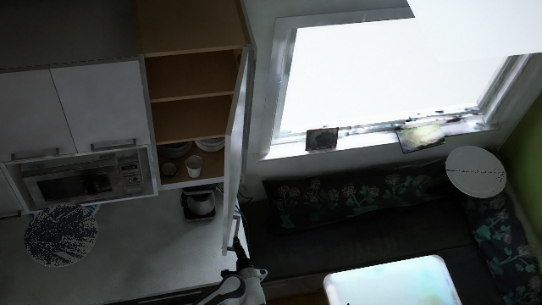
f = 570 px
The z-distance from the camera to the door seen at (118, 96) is 2.06 m.
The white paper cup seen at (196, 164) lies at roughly 2.71 m from the camera.
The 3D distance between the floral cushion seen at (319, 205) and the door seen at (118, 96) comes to 1.79 m.
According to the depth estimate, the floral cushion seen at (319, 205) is 3.54 m from the camera.
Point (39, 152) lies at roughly 2.24 m from the camera.
